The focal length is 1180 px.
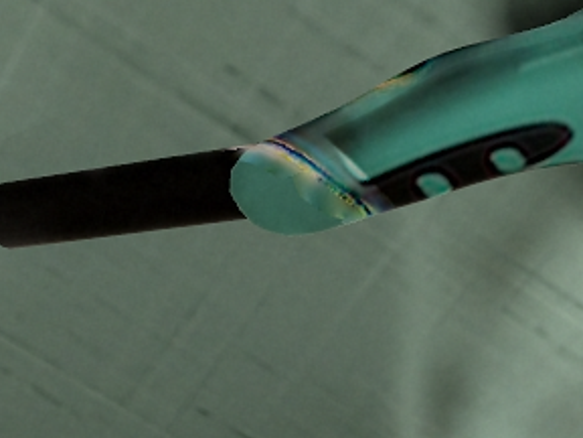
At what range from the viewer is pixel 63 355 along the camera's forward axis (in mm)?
326

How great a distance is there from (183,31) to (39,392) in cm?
11.8

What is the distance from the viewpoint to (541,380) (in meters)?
0.297

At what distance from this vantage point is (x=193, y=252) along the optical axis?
0.301 meters

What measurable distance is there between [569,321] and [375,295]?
0.049 metres

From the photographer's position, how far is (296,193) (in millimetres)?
252

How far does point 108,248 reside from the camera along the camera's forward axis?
306mm

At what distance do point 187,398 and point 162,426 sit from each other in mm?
13

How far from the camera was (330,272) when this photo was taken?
0.968ft

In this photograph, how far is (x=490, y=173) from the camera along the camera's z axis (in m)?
0.247

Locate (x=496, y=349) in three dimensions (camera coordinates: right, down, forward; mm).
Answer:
(52, 33, 295)

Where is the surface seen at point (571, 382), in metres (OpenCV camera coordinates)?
(0.071, 0.042, 0.295)

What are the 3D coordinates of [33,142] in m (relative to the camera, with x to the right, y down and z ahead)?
(-0.063, -0.019, 0.296)

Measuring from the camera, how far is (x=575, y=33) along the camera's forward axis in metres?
0.234

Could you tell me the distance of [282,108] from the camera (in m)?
0.277
